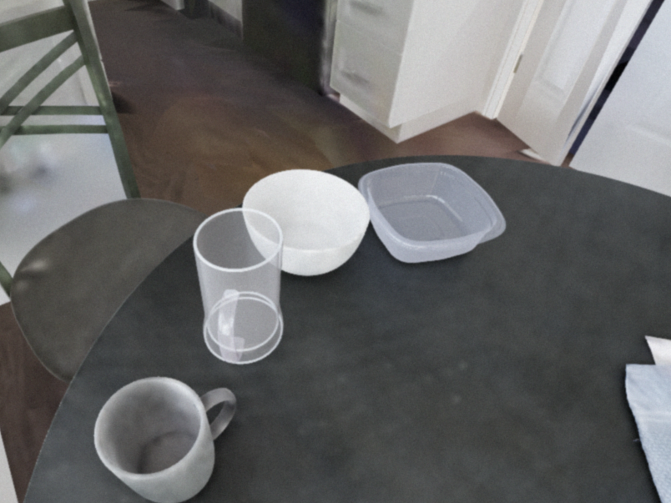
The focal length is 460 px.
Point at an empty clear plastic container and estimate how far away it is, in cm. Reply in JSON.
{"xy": [425, 204], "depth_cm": 71.2}
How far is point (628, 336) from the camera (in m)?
0.55
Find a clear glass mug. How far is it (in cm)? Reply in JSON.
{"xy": [245, 264], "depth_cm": 53.0}
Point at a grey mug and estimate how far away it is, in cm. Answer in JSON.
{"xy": [170, 446], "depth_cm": 45.4}
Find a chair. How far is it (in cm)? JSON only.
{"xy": [145, 231], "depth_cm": 107.0}
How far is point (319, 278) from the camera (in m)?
0.61
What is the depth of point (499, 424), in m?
0.48
